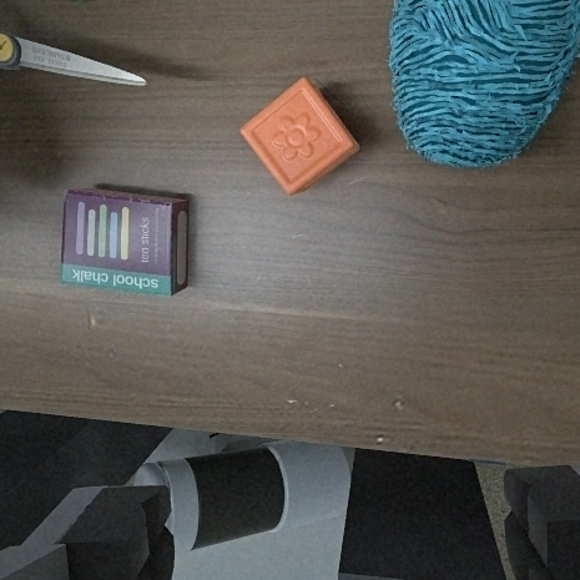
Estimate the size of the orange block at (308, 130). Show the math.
Real size ≈ 5.5 cm
Opposite edges: (264, 163), (334, 111)
Size in pixels = √((334 − 264)² + (163 − 111)²) = 87 px
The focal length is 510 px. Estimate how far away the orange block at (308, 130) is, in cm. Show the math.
Distance from the camera = focal length × real size / size in pixels = 510 × 5.5 / 87 = 32.2 cm
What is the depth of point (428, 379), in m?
0.397
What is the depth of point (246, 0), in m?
0.371
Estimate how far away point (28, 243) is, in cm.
42.2
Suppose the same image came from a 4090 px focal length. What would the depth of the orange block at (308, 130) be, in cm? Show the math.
Distance from the camera = focal length × real size / size in pixels = 4090 × 5.5 / 87 = 258.6 cm
